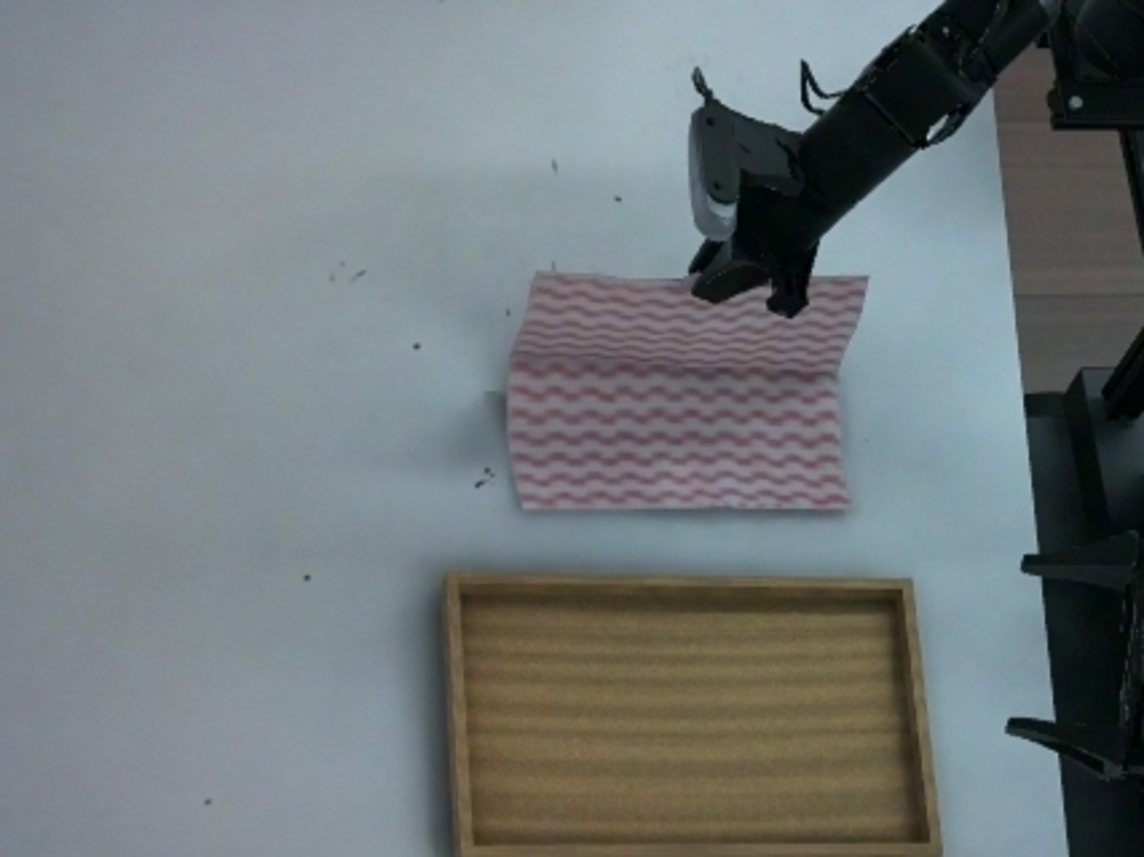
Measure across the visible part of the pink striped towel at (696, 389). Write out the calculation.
Actual span ≈ 23.3 cm
Edge pixels: (506, 389), (837, 389)
Apparent span = 837 − 506 = 331 px
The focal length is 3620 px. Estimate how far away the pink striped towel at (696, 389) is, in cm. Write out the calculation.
Depth = focal length × actual span / apparent span = 3620 × 23.3 / 331 = 254.8 cm
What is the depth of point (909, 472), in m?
2.54
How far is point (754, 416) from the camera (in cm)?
251.3
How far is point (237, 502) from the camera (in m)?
2.40
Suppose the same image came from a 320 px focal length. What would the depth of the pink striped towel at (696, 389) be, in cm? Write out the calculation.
Depth = focal length × actual span / apparent span = 320 × 23.3 / 331 = 22.5 cm
